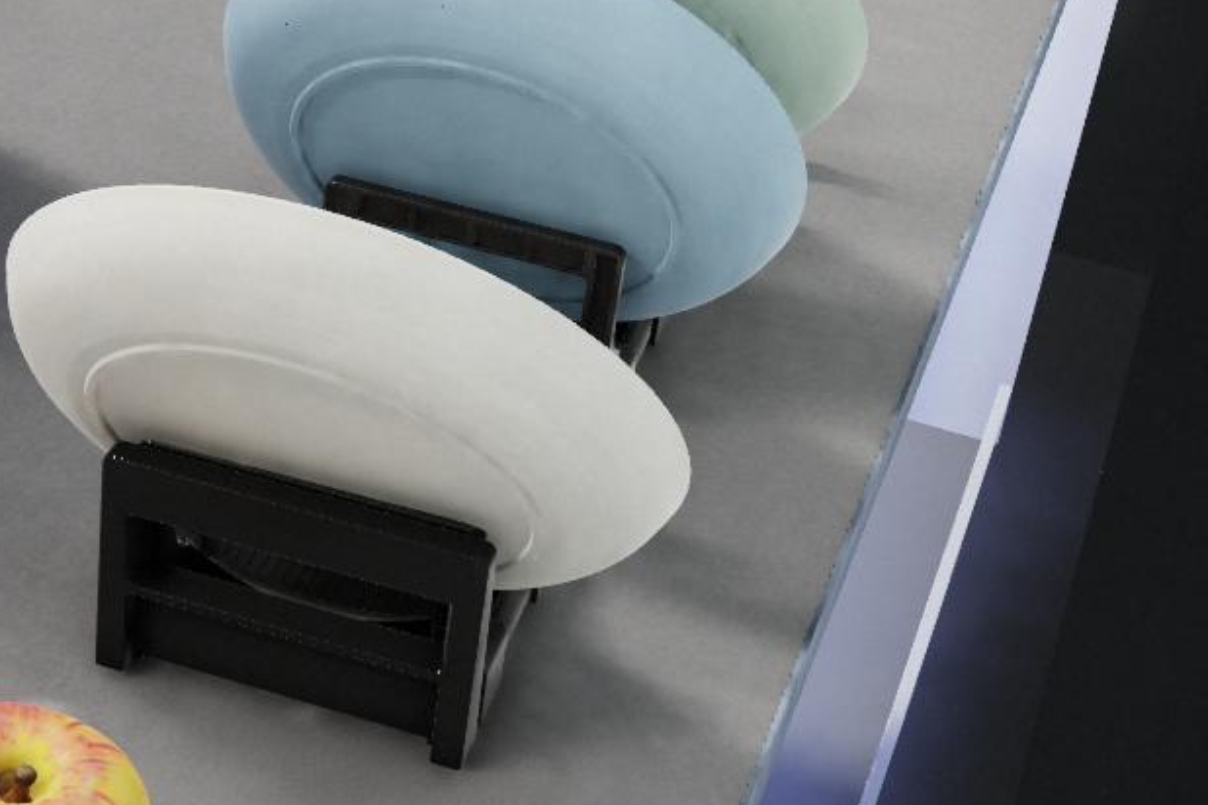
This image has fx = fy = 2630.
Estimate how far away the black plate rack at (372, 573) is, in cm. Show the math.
Real size ≈ 12.0 cm
Edge pixels: (99, 540), (503, 659)
Apparent size = √((503 - 99)² + (659 - 540)²) = 421 px
Distance from the camera = focal length · real size / apparent size = 2630 · 12.0 / 421 = 75.0 cm
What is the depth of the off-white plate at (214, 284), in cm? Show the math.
Real size ≈ 18.9 cm
Edge pixels: (8, 256), (685, 496)
Apparent size = √((685 - 8)² + (496 - 256)²) = 718 px
Distance from the camera = focal length · real size / apparent size = 2630 · 18.9 / 718 = 69.2 cm
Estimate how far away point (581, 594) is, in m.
0.813
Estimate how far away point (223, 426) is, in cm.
70.8
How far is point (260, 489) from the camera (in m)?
0.716
